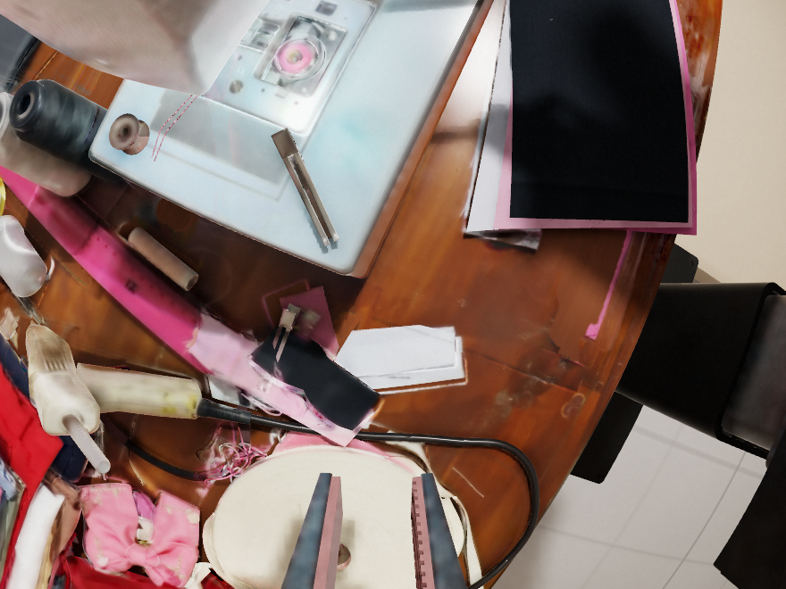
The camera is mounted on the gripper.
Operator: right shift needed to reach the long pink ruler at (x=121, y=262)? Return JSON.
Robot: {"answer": false}
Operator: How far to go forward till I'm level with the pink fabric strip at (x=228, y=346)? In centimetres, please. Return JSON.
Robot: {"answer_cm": 14.0}
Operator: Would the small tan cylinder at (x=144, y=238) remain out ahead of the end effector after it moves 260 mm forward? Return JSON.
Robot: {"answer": false}
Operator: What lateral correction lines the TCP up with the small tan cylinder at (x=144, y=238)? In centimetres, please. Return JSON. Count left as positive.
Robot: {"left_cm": 16.5}
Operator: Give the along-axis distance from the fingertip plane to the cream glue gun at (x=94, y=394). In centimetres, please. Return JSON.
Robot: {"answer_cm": 7.9}
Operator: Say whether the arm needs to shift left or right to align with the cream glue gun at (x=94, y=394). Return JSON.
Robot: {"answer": "left"}
